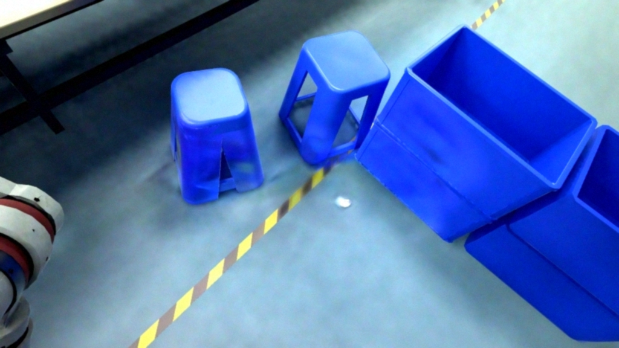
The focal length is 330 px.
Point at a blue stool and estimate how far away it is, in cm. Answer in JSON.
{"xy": [207, 99], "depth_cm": 109.5}
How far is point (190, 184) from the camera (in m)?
1.284
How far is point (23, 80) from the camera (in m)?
1.167
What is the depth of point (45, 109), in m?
1.300
